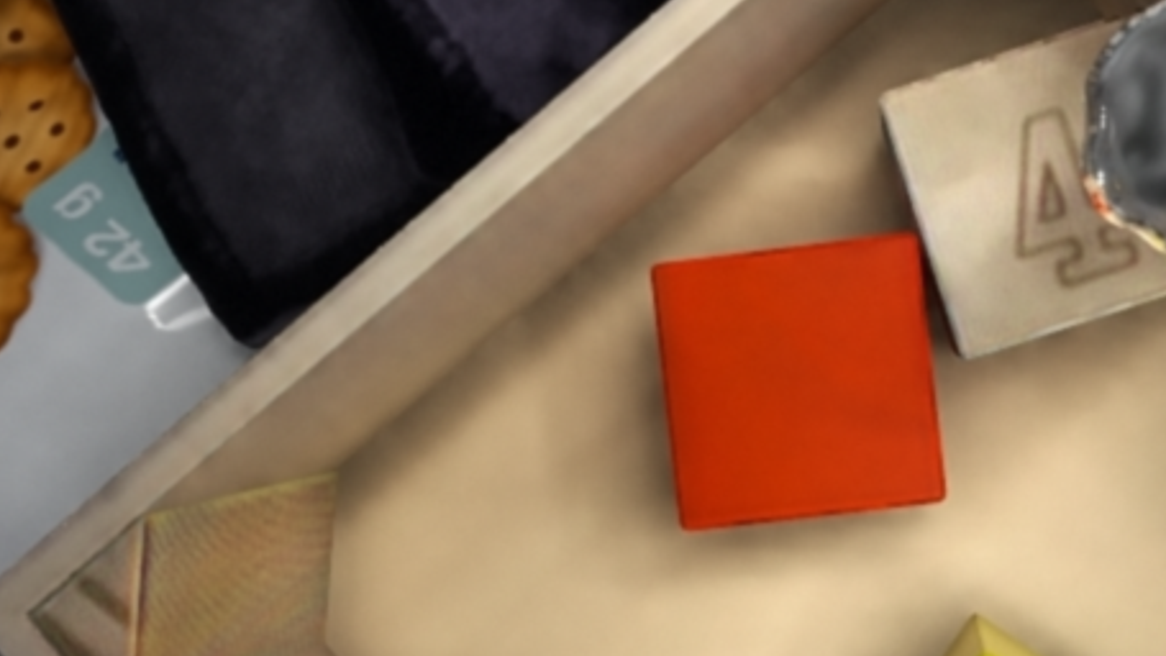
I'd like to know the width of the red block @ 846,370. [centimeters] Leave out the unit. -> 2.8
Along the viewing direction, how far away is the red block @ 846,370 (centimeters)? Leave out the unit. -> 19.6
